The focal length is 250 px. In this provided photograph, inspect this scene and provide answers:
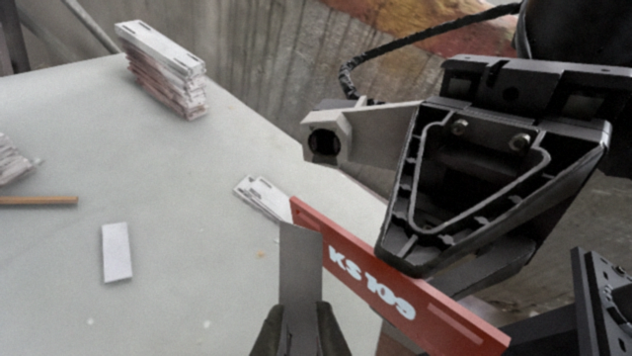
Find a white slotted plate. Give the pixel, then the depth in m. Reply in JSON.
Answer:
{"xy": [269, 196], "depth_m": 0.254}

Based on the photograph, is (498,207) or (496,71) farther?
(496,71)

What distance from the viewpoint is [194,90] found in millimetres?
257

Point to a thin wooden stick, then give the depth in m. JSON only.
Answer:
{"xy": [33, 200], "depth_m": 0.169}

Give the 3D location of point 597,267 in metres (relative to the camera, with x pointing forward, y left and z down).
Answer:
(0.337, -0.377, 0.119)

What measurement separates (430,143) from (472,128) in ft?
0.054

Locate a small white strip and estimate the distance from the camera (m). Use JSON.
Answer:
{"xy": [117, 262], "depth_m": 0.170}

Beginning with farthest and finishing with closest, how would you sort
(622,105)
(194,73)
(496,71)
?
(194,73), (496,71), (622,105)

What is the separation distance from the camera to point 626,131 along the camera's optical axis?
14.4 cm

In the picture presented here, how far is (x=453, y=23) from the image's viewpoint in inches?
7.92

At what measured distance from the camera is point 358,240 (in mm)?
80

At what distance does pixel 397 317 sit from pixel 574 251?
467 mm

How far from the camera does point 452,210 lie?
0.128m

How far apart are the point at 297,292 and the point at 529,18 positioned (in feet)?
0.626

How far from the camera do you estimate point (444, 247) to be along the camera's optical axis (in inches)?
2.91

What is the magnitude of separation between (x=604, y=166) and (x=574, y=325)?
11.17 inches

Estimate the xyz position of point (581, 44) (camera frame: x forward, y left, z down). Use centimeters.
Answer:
(12.8, -13.5, -6.8)

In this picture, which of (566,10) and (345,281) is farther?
(566,10)

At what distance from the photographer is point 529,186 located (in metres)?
0.083

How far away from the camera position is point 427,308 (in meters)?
0.068
